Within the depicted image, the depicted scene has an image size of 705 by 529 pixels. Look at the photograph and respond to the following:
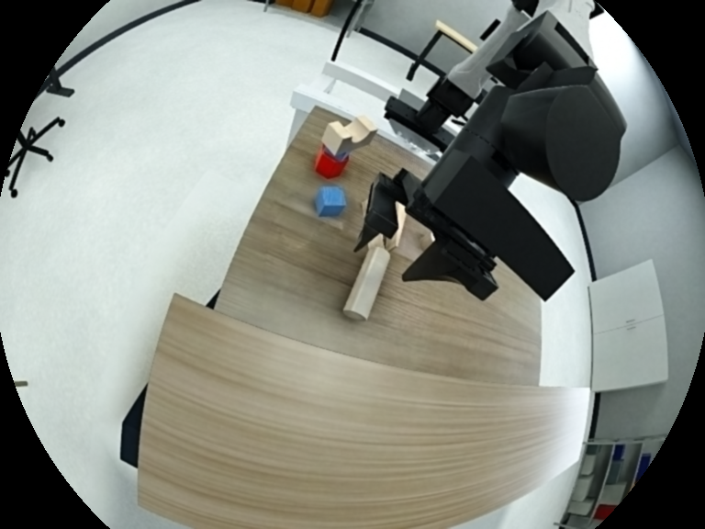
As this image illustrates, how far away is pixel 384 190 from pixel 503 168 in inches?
3.66

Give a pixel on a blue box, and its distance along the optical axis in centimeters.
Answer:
(326, 196), 29.7 centimeters

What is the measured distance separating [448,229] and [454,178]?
0.209 feet

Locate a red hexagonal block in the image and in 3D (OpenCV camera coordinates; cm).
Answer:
(323,160), at (-3.9, -14.2, 31.5)

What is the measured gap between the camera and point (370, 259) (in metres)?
0.297

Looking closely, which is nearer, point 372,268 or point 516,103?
point 516,103

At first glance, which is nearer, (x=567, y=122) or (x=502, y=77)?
(x=567, y=122)

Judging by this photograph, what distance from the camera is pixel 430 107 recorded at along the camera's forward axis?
0.426 metres

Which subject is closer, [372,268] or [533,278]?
[533,278]

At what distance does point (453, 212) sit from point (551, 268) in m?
0.065

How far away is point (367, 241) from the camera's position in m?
0.221

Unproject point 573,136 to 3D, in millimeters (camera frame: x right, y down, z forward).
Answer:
(97, -56, 67)

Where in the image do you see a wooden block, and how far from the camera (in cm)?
(341,144), 25.7 cm

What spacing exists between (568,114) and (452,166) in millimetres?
64

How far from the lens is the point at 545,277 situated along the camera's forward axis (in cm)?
10.0

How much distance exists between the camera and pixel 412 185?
0.549ft

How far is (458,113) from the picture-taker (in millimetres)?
391

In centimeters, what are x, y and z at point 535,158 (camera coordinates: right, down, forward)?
(8.7, -5.0, 8.7)

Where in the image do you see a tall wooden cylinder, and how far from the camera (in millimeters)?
[375,258], 296 millimeters

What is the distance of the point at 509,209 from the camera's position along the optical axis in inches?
3.41

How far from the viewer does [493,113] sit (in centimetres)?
12.7
